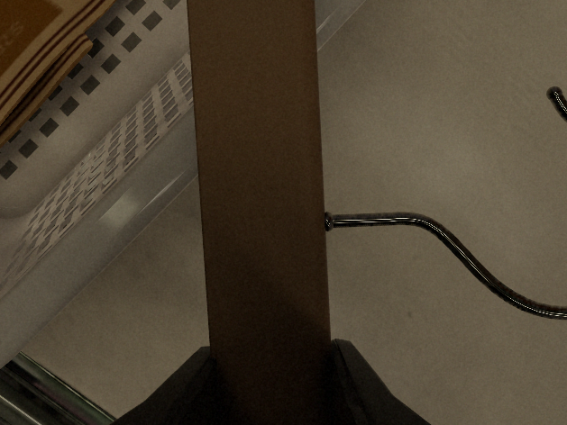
Range to the empty wooden hanger seen at (270, 143)?
124 millimeters

Range to the surface at (297, 16)?
119 millimeters

Range to the surface at (317, 299)?
130 millimeters

